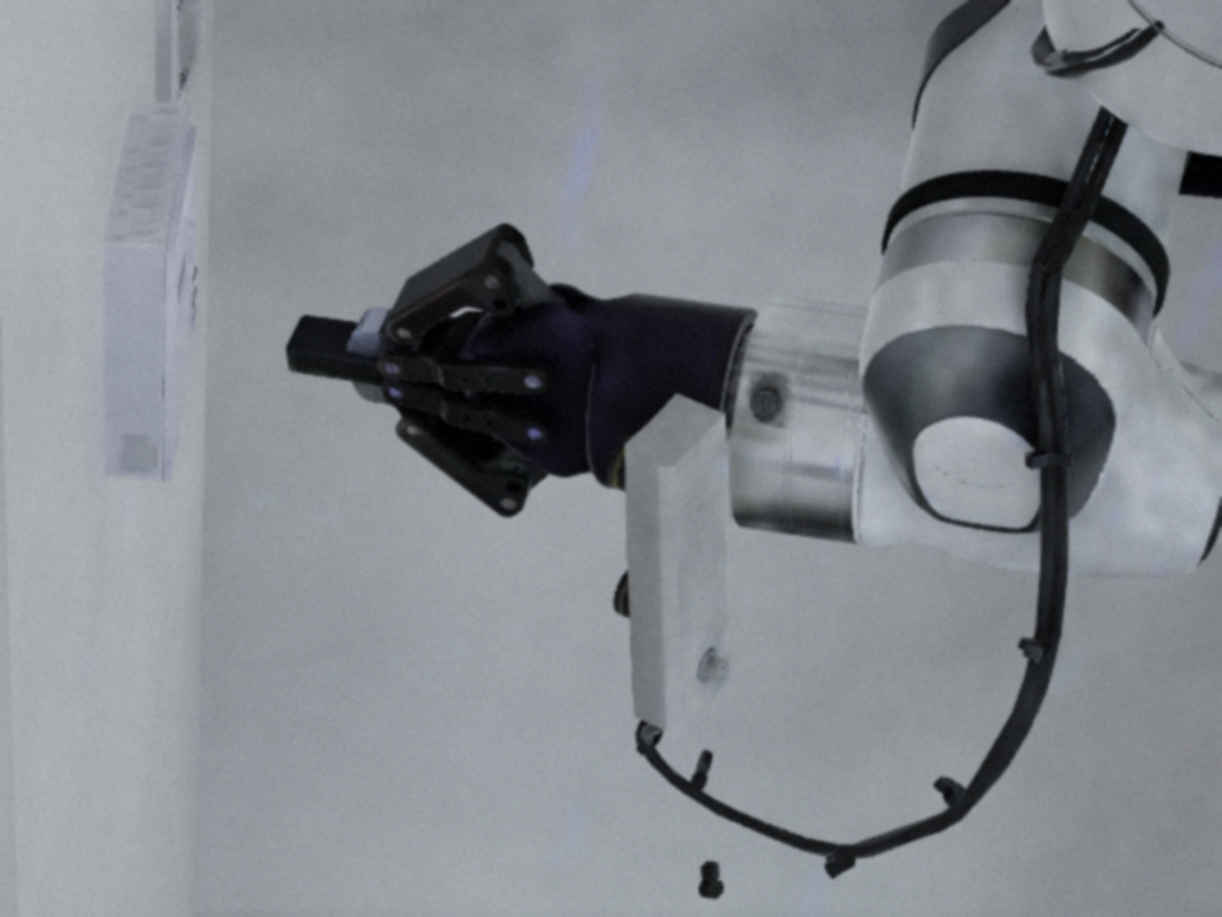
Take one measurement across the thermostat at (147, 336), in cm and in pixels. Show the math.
Actual size ≈ 13.9 cm
Endpoints: (145, 479), (152, 103)
Apparent size = √((152 - 145)² + (479 - 103)²) = 376 px
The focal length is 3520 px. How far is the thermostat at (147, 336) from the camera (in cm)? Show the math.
Distance from the camera = focal length · actual size / apparent size = 3520 · 13.9 / 376 = 130.1 cm
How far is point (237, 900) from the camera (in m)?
2.063
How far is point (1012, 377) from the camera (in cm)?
116.6
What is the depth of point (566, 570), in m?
1.868
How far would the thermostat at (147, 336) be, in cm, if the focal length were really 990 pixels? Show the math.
Distance from the camera = focal length · actual size / apparent size = 990 · 13.9 / 376 = 36.6 cm
